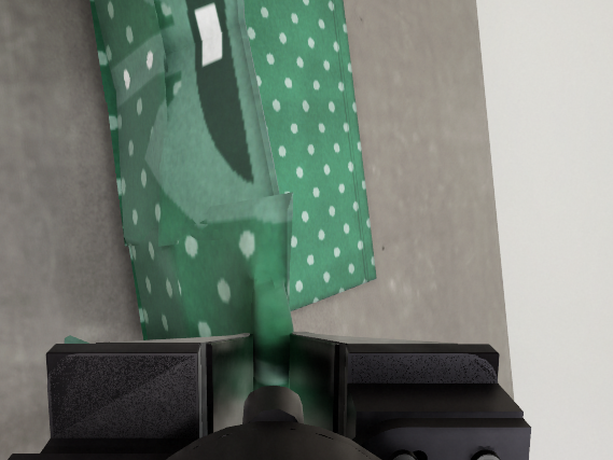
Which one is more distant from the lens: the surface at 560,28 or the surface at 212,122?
surface at 560,28
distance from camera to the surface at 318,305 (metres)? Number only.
0.467
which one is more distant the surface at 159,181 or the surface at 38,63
surface at 38,63
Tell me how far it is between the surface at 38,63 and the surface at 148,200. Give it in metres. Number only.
0.108
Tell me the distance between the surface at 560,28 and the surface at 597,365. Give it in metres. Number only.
0.418
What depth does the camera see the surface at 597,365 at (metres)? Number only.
0.716
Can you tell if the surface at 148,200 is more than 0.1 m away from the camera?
yes
